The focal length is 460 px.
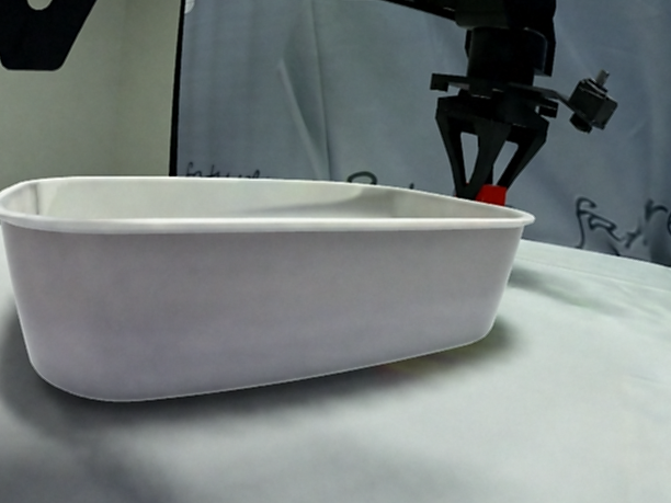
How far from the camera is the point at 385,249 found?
0.164 m

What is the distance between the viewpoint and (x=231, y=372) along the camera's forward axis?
0.153 meters

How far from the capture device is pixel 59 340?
0.125 meters

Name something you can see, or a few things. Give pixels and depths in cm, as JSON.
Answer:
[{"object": "white plastic box", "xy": [284, 308], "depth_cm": 15.3}]

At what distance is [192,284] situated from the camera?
133 mm

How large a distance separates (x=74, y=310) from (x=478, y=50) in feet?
1.094

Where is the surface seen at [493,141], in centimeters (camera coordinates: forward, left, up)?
(32.5, -12.0, 8.0)

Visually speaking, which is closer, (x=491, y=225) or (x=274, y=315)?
(x=274, y=315)

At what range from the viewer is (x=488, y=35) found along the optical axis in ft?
1.046

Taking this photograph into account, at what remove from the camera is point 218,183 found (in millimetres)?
299

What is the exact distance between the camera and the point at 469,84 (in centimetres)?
31.4

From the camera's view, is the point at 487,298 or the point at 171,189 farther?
the point at 171,189

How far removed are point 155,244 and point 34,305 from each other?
1.89 inches

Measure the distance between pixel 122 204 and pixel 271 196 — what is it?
0.341 ft

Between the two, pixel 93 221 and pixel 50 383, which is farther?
pixel 50 383

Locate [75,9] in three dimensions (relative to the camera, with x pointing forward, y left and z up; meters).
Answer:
(0.085, 0.059, 0.057)

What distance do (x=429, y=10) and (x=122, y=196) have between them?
0.307m

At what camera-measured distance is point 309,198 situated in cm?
33.6
